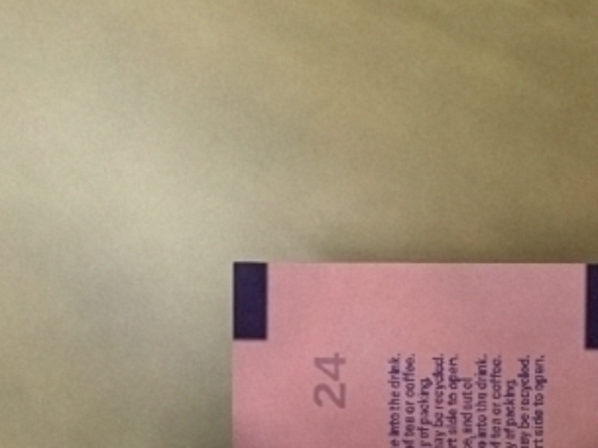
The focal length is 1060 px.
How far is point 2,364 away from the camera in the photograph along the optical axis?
0.443 feet

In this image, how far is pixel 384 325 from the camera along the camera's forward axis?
0.309 feet

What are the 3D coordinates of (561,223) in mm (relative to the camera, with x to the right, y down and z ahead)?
(33, 0, 134)

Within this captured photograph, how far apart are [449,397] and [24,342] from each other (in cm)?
6.3

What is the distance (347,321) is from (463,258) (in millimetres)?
43

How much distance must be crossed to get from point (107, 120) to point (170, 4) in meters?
0.016

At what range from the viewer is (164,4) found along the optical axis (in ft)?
0.437

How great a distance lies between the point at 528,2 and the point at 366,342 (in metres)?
0.058

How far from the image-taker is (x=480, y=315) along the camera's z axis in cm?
9.4

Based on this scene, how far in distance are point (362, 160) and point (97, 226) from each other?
0.113ft

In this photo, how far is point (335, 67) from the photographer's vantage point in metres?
0.133

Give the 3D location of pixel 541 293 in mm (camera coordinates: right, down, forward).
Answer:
(22, 6, 94)

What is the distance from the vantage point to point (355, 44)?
0.437 feet

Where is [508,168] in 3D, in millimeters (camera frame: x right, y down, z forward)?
(26, -7, 133)

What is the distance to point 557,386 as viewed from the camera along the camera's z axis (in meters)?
0.094

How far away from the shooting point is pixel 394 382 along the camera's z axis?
9.4 centimetres

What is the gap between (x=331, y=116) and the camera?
0.438 feet
